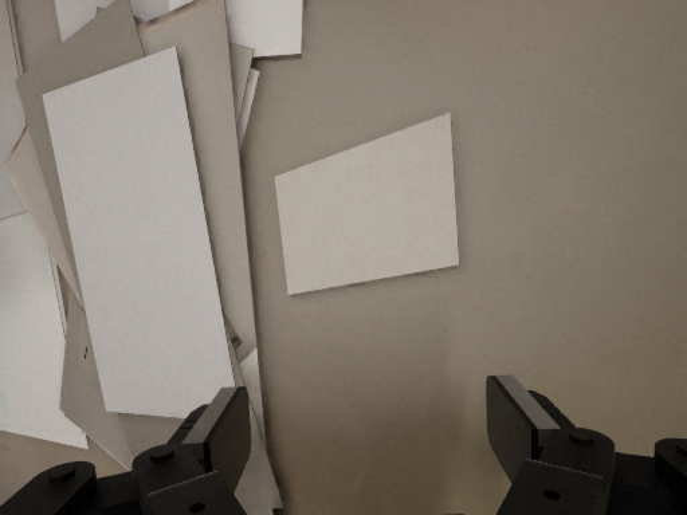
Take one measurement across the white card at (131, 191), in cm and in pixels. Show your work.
Real span ≈ 22.8 cm
Endpoints: (109, 69), (172, 416)
Span in pixels = √((172 - 109)² + (416 - 69)²) = 353 px
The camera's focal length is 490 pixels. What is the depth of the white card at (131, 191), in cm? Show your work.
Depth = focal length · real span / span in pixels = 490 · 22.8 / 353 = 31.6 cm
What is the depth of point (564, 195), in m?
0.203
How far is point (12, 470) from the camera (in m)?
0.475
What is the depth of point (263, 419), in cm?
29.6
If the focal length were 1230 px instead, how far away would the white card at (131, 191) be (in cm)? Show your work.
Depth = focal length · real span / span in pixels = 1230 · 22.8 / 353 = 79.4 cm
